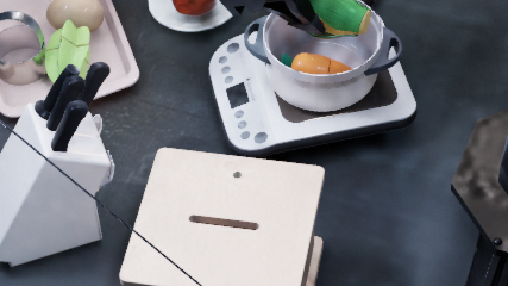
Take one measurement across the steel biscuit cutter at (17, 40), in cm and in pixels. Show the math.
Physical size ≈ 8.0 cm
Opposite edges: (11, 10), (26, 84)
Size in the image = √((26 − 11)² + (84 − 10)²) = 76 px
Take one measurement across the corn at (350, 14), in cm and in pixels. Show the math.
Physical size ≈ 5.1 cm
Opposite edges: (317, 14), (371, 15)
Size in the image = √((371 − 317)² + (15 − 14)²) = 54 px
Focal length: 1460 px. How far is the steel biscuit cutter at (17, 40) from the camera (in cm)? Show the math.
Distance = focal length × physical size / size in the image = 1460 × 8.0 / 76 = 153.7 cm
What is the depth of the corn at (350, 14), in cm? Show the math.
Distance = focal length × physical size / size in the image = 1460 × 5.1 / 54 = 137.9 cm
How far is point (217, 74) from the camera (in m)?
1.46
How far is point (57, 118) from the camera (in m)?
1.28
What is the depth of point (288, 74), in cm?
136.6
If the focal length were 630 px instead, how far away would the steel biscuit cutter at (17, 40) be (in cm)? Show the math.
Distance = focal length × physical size / size in the image = 630 × 8.0 / 76 = 66.3 cm
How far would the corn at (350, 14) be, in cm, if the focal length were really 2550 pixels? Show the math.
Distance = focal length × physical size / size in the image = 2550 × 5.1 / 54 = 240.8 cm
